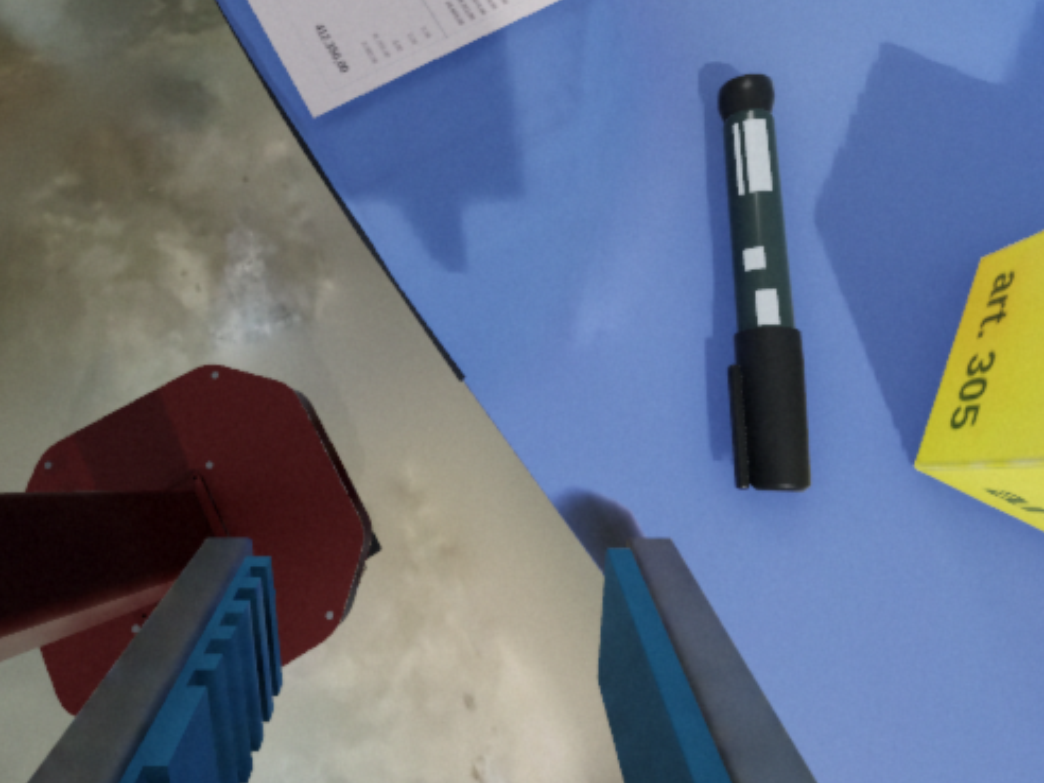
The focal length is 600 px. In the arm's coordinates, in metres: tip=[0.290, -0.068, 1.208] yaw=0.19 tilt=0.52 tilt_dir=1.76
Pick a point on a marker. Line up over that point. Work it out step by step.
Marker: at (779, 372)
Going straight down, the gripper lands at: (463, 491)
Gap right in the picture ≈ 0.092 m
Gap up in the picture ≈ 0.048 m
Picture right, in the arm's axes = (cos(yaw), sin(yaw)) = (cos(0.19), sin(0.19)) = (0.982, 0.189)
Picture up, in the arm's axes = (-sin(yaw), cos(yaw)) = (-0.189, 0.982)
Move = gap right · picture right + gap up · picture up = 0.092 · (0.982, 0.189) + 0.048 · (-0.189, 0.982) = (0.081, 0.065) m
Goal = tip + move = (0.290, -0.068) + (0.081, 0.065) = (0.371, -0.003) m
Distance to move = √(0.081² + 0.065²) = 0.104 m
Lined up before the move (within 0.02 m)? 0.104 ≥ 0.02, so no
